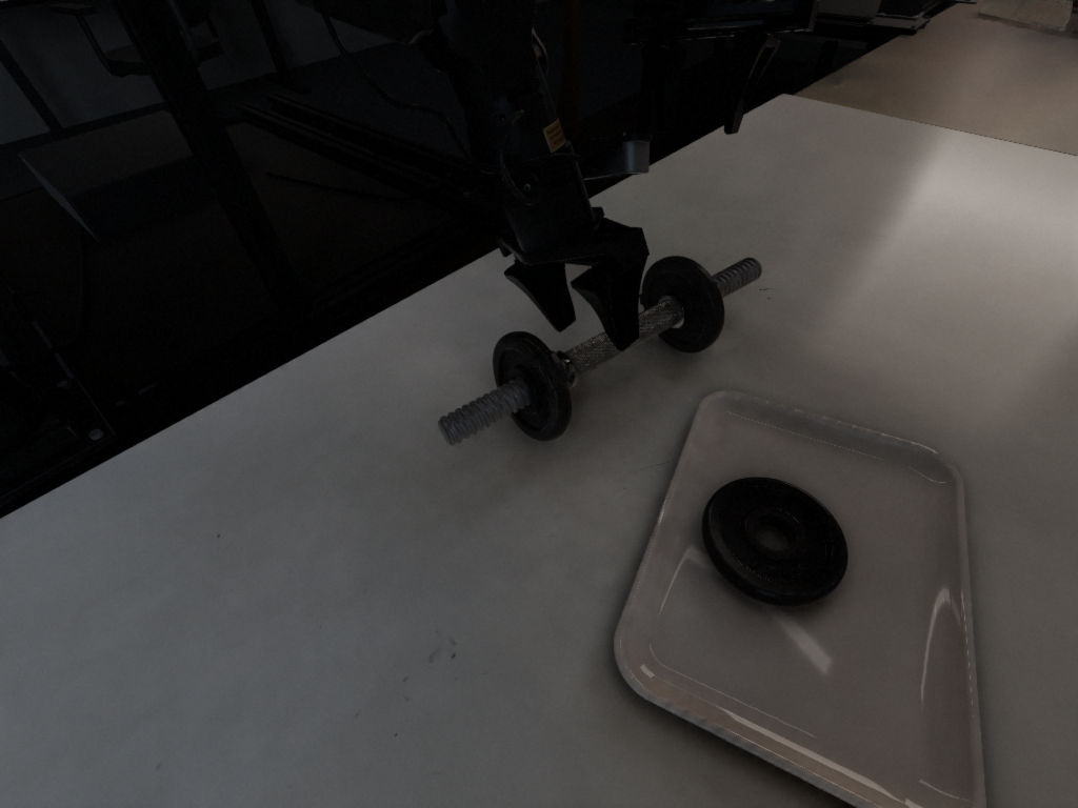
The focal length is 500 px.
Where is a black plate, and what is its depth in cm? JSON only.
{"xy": [551, 407], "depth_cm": 37.3}
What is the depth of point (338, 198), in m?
0.790
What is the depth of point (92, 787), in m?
0.280
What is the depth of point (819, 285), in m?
0.555
